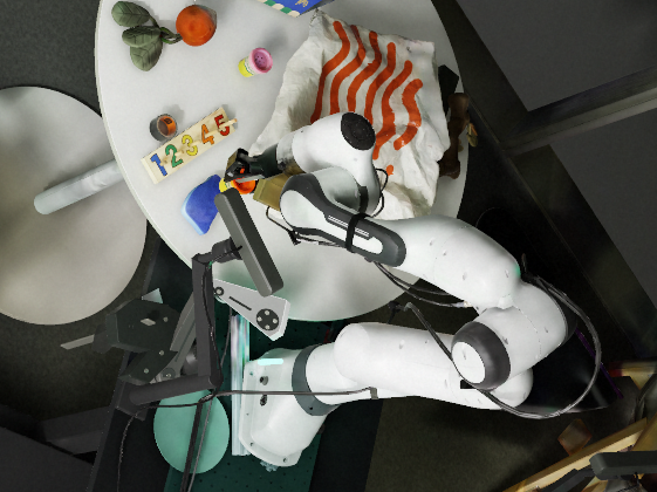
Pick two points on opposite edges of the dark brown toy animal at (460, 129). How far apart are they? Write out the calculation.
Actual size ≈ 18.0 cm
Opposite edges: (452, 178), (467, 93)
Apparent size = √((467 − 452)² + (178 − 93)²) = 86 px
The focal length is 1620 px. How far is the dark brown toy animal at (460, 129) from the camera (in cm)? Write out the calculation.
Depth = focal length × actual size ÷ apparent size = 1620 × 18.0 ÷ 86 = 339.1 cm
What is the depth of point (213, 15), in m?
3.04
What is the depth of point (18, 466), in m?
3.61
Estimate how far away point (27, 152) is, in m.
4.06
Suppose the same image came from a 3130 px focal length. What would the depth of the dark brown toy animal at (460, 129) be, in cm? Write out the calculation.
Depth = focal length × actual size ÷ apparent size = 3130 × 18.0 ÷ 86 = 655.1 cm
